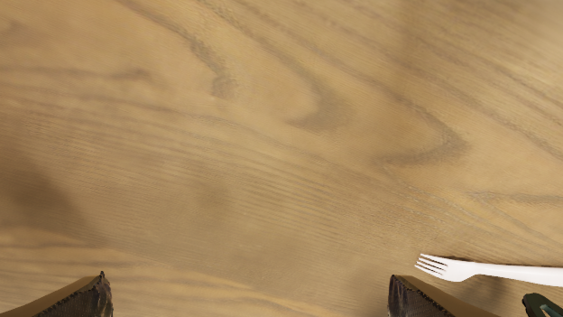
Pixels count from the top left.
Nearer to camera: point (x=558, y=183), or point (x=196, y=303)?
point (x=558, y=183)
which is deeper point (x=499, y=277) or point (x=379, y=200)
point (x=499, y=277)
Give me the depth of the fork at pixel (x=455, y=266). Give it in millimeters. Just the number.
395
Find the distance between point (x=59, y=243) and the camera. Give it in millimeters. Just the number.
389
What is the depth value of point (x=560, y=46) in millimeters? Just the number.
284
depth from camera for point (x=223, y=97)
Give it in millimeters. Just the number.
303
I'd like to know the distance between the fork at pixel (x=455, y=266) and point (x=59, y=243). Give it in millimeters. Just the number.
345
